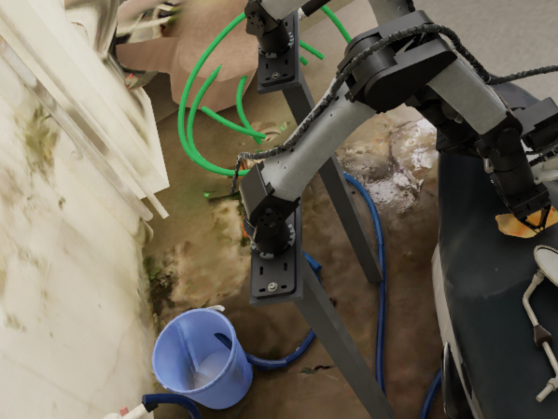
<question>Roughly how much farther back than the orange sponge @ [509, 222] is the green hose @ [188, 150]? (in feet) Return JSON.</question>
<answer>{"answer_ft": 4.2}</answer>
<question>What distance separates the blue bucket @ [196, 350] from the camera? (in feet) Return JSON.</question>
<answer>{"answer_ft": 7.2}</answer>
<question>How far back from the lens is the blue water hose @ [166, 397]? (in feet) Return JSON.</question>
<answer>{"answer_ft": 5.3}</answer>
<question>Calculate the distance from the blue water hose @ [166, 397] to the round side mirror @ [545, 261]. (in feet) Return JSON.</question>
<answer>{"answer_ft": 3.0}</answer>
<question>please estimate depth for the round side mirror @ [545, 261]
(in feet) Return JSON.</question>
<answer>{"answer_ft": 3.6}</answer>
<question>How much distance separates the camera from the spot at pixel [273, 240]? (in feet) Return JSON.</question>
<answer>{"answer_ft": 3.6}</answer>
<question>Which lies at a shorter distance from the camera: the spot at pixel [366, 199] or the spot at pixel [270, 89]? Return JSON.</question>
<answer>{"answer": "spot at pixel [270, 89]"}</answer>
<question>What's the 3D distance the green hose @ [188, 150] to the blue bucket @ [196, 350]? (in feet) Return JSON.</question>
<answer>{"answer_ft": 2.4}</answer>
